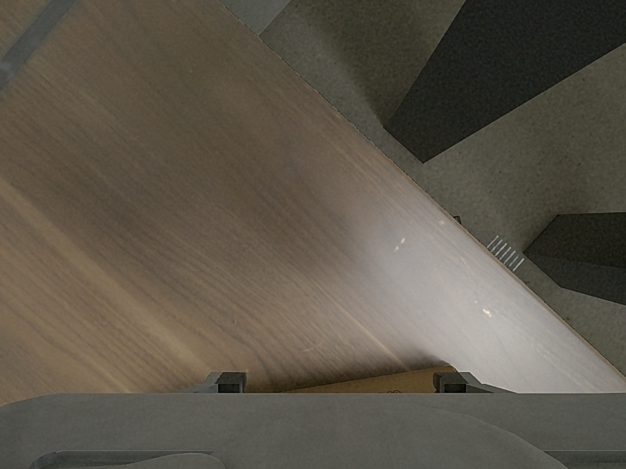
Prompt: Report the depth value at the spot at pixel (x=396, y=104). [m] A rough figure will do.
Response: 1.20

Prompt: Report the depth value at the spot at pixel (x=519, y=28). [m] A rough figure will do.
Response: 0.47

Prompt: Report the depth value at the spot at pixel (x=257, y=401). [m] A rough figure will do.
Response: 0.13

Prompt: Report the depth value at the spot at pixel (x=508, y=285). [m] A rough figure will do.
Response: 0.34

